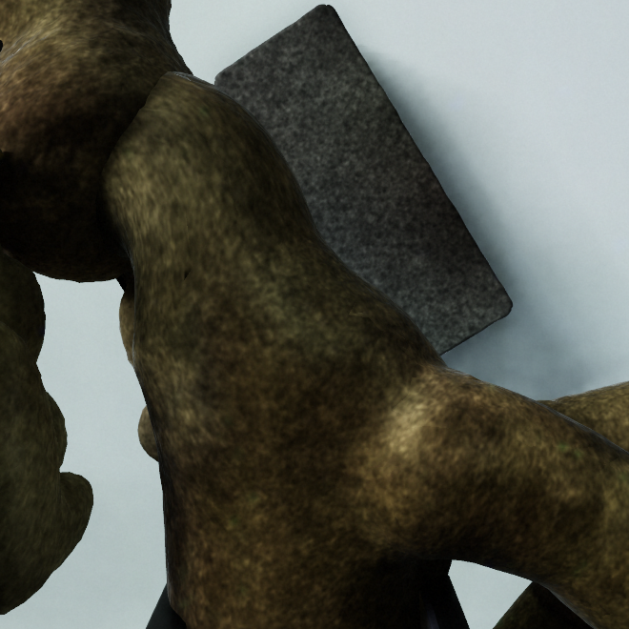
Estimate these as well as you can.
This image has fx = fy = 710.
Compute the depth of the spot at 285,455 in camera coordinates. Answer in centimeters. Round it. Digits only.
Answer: 11
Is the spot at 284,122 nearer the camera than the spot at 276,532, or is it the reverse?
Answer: spot at 276,532
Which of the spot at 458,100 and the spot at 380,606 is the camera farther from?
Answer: spot at 458,100
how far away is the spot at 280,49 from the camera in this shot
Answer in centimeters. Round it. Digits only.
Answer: 24
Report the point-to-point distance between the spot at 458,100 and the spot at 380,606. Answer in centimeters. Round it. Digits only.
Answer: 21
